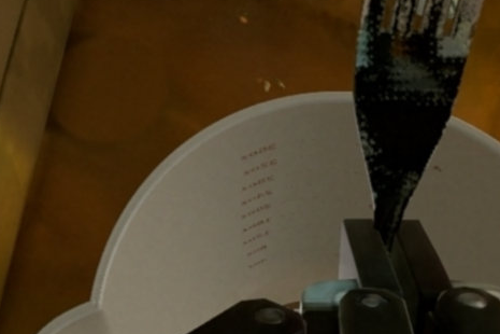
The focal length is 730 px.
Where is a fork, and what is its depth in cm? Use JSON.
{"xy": [396, 149], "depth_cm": 15.2}
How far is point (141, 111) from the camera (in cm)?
32.6
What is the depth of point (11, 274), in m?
0.304
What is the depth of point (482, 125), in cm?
32.5
